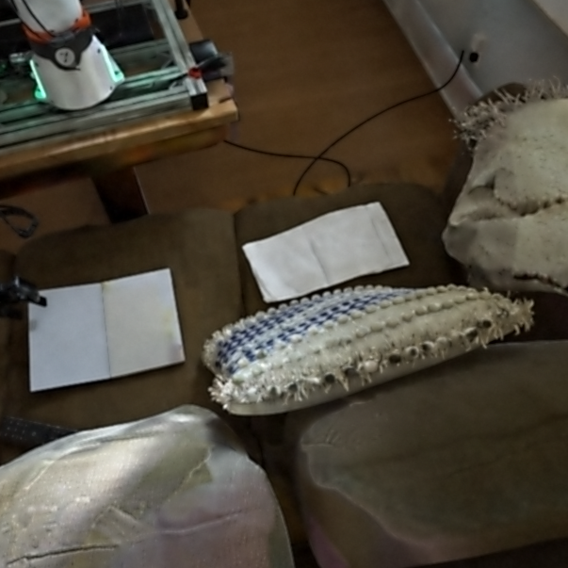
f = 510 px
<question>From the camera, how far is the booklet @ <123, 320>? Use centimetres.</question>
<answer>111.8</answer>
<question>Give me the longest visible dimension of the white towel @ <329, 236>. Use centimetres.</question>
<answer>34.8</answer>
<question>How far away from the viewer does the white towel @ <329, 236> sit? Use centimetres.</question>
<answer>119.9</answer>
